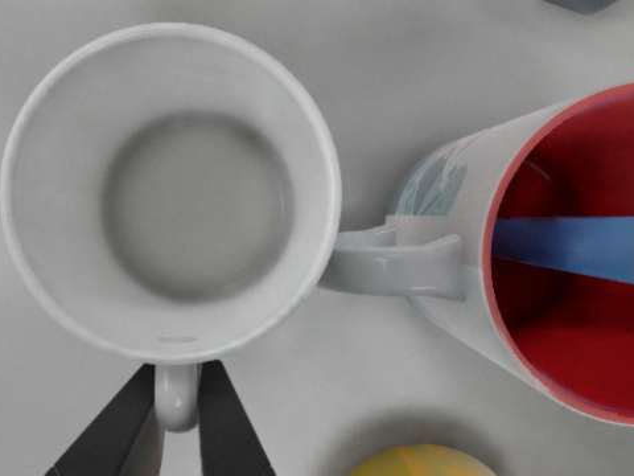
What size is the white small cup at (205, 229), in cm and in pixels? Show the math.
Actual span ≈ 5.8 cm
Endpoints: (49, 72), (291, 315)
Span in the image = sqrt((291 - 49)^2 + (315 - 72)^2) = 343 px
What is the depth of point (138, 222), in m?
0.149
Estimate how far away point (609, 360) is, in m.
0.167
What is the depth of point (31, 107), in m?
0.093
